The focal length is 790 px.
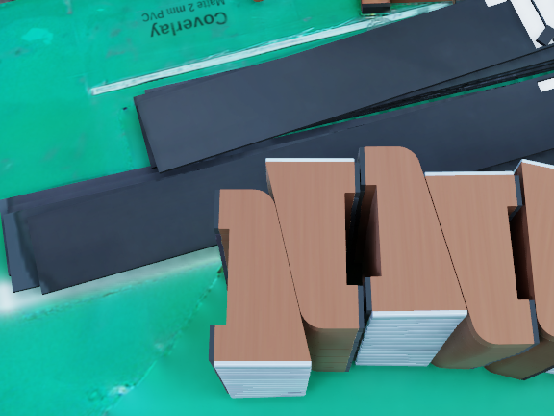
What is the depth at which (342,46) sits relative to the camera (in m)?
0.983

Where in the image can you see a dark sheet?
(499, 70)

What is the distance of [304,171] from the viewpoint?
70.2 centimetres

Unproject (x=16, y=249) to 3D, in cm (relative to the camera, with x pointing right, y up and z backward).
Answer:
(-29.6, -4.8, -90.8)

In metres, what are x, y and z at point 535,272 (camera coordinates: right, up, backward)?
(0.219, -0.054, -0.666)

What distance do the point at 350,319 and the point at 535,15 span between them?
551 mm

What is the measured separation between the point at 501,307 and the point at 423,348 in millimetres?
141

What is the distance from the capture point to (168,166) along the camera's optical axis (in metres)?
0.930

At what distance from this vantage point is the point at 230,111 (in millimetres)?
954

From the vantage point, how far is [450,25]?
3.251 ft

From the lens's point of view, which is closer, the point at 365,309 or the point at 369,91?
the point at 365,309

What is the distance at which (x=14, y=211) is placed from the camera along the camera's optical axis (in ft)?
3.050

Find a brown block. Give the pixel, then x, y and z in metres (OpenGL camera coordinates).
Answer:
[474,227], at (0.171, -0.017, -0.681)

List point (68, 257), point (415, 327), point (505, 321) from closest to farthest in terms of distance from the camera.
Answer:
1. point (505, 321)
2. point (415, 327)
3. point (68, 257)

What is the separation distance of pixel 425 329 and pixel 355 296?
0.088m

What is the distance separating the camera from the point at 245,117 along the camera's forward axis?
95.1 centimetres

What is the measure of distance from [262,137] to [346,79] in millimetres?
129

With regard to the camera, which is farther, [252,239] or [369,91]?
[369,91]

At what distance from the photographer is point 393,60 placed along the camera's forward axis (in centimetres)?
97.4
